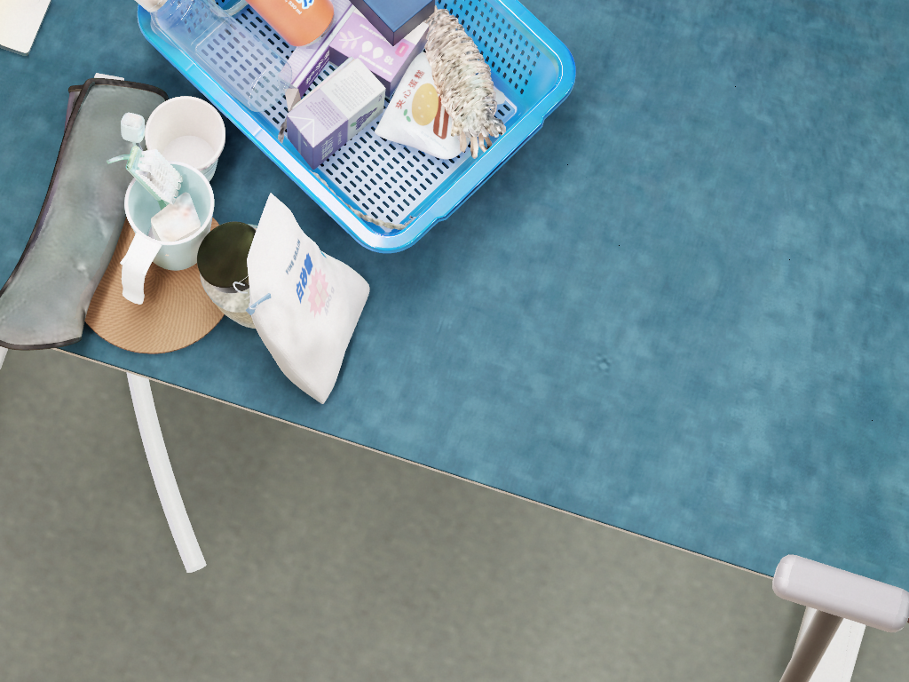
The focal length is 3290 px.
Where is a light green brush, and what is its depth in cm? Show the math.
Position in the image: (157, 173)
Edges: (142, 185), (167, 160)
Span in the image = sqrt((167 - 142)^2 + (185 - 160)^2) = 35 px
Real span ≈ 3.1 cm
Distance = focal length * real span / span in the image = 3290 * 3.1 / 35 = 291.4 cm
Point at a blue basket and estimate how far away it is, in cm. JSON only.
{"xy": [441, 196], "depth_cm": 298.0}
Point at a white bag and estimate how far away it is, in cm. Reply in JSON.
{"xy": [313, 284], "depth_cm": 296.6}
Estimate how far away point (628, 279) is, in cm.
307.6
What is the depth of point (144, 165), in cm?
292.1
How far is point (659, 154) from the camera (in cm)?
311.1
